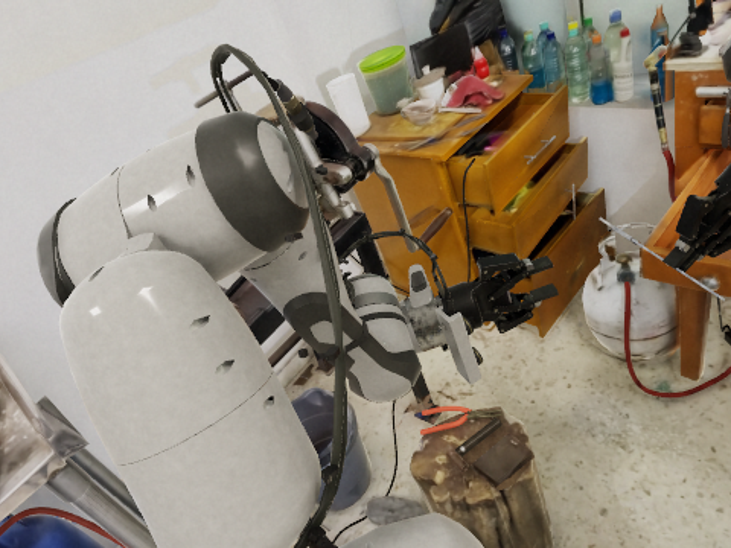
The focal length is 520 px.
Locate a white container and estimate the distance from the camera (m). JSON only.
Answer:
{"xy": [337, 90], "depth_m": 1.742}

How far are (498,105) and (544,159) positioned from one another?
0.22 metres

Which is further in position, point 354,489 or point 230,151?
point 354,489

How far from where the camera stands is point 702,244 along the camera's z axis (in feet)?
2.53

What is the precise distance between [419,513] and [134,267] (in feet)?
4.49

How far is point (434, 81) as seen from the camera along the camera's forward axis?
1.73 meters

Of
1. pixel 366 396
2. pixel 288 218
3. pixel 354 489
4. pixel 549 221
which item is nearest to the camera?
pixel 288 218

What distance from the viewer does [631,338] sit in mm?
1480

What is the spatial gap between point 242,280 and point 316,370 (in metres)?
0.96

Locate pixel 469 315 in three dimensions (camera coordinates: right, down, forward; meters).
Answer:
(0.154, 0.062, 0.771)

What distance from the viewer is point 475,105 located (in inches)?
65.94

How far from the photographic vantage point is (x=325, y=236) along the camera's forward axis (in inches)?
13.42

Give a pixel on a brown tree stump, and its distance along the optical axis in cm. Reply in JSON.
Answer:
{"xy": [507, 513], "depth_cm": 112.2}

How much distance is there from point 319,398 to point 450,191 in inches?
30.19

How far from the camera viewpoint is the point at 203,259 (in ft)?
1.17

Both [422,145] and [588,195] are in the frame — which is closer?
[422,145]

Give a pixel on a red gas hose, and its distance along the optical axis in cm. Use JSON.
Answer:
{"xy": [628, 329], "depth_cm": 141.0}

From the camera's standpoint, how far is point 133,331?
27.9cm

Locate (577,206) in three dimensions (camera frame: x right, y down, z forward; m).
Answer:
(0.759, -0.242, 1.867)

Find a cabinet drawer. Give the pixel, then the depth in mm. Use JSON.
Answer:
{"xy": [535, 145], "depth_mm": 1586}

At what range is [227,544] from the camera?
0.29 m
